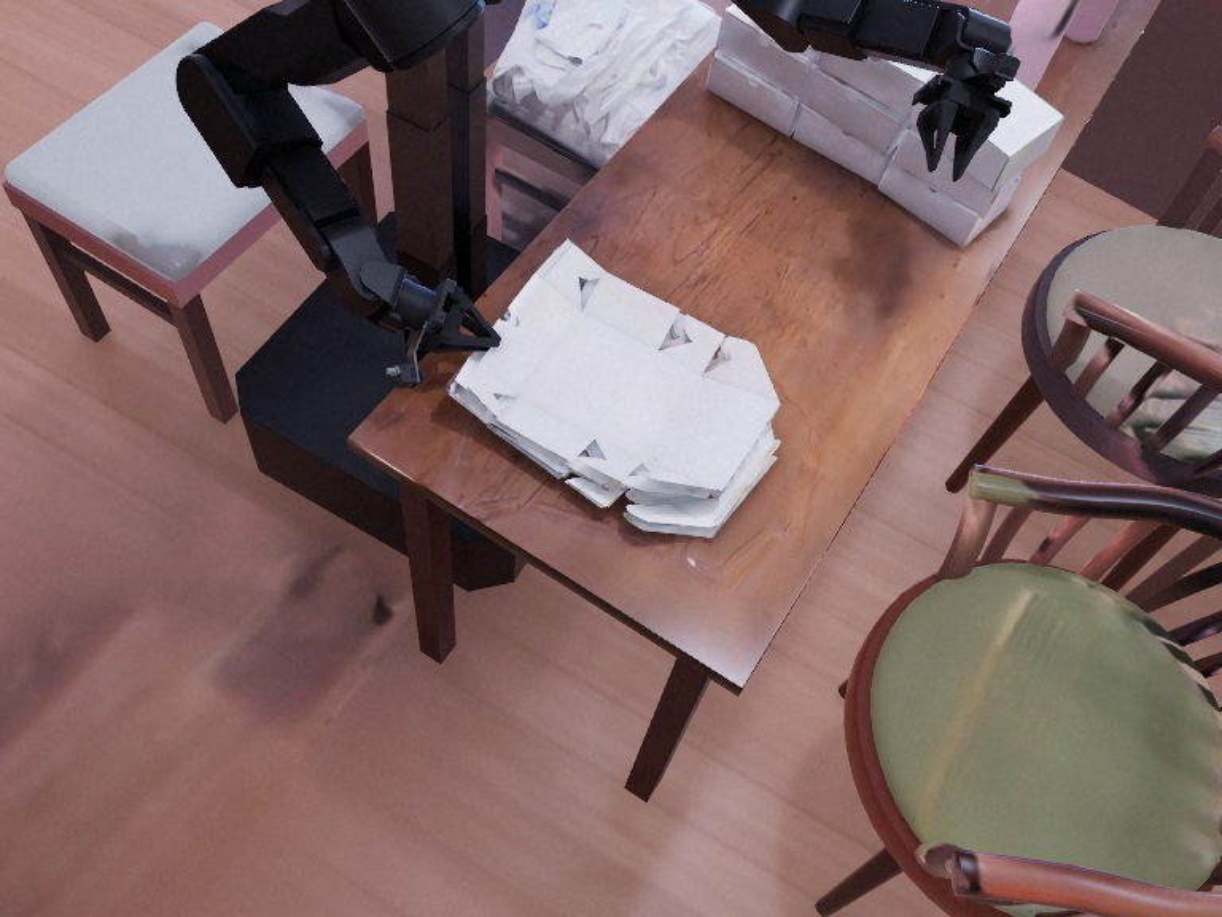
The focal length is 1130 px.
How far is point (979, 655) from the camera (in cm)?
162.6
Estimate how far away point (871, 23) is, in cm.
148.0
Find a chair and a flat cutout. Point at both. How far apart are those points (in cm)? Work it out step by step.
Chair: pixel (987, 752), depth ≈ 155.2 cm
Flat cutout: pixel (559, 257), depth ≈ 153.1 cm
Offset in the image plane ≈ 89.3 cm
Depth offset = 155.2 - 153.1 = 2.1 cm
Total distance = √(offset in the image plane² + depth offset²) = √(89.3² + 2.1²) = 89.3 cm
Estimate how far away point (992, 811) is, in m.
1.512
